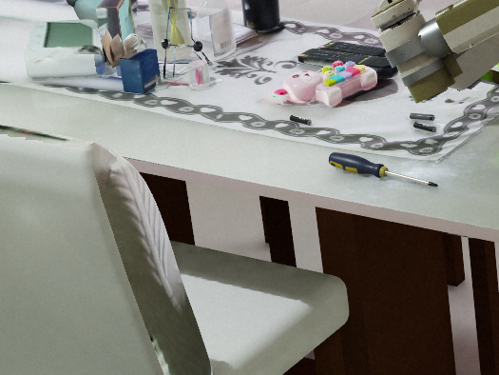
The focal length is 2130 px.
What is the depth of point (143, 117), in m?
3.77
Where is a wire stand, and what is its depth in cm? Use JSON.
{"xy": [199, 47], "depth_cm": 389.1}
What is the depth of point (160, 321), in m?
3.30
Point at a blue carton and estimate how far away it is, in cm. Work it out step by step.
Pixel: (121, 52)
Endpoints: (112, 67), (151, 48)
Span in the image = √((151 - 112)² + (67 - 48)²) = 43 px
Real span ≈ 7.9 cm
Depth = focal length · real span / span in the image = 2130 · 7.9 / 43 = 391.3 cm
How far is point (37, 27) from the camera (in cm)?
401.5
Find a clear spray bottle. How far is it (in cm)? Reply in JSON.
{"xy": [212, 24], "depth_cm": 394.2}
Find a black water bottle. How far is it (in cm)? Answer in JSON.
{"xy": [262, 9], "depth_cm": 407.0}
